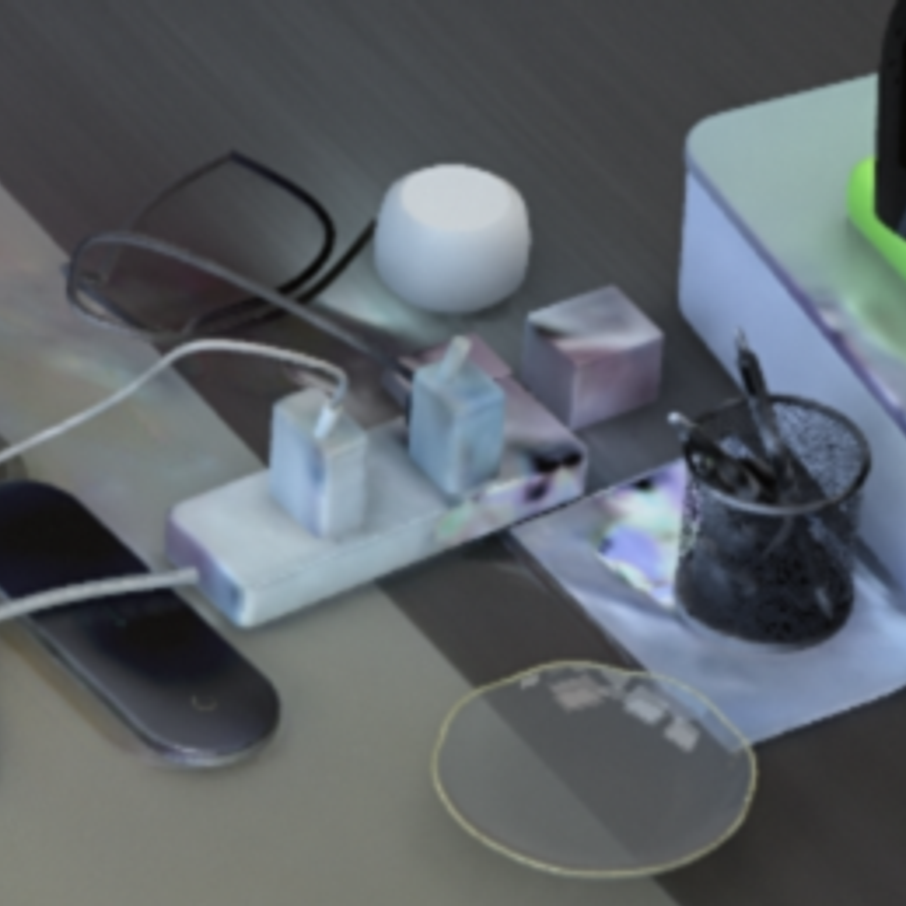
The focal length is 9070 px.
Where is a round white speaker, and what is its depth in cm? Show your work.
Location: (477, 257)
Edge pixels: (374, 239), (531, 239)
Span in pixels = 531 − 374 = 157 px
Real span ≈ 8.1 cm
Distance from the camera = focal length × real span ÷ span in pixels = 9070 × 8.1 ÷ 157 = 467.9 cm
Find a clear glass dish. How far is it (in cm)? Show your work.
Location: (526, 795)
Edge pixels: (437, 743), (747, 801)
Span in pixels = √((747 − 437)² + (801 − 743)²) = 315 px
Real span ≈ 15.2 cm
Distance from the camera = focal length × real span ÷ span in pixels = 9070 × 15.2 ÷ 315 = 437.7 cm
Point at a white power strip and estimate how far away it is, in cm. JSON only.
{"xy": [239, 550], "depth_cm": 445.6}
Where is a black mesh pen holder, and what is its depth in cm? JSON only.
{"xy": [729, 596], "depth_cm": 443.8}
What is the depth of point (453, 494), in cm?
449.6
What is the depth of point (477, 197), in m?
4.651
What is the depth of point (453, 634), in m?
4.461
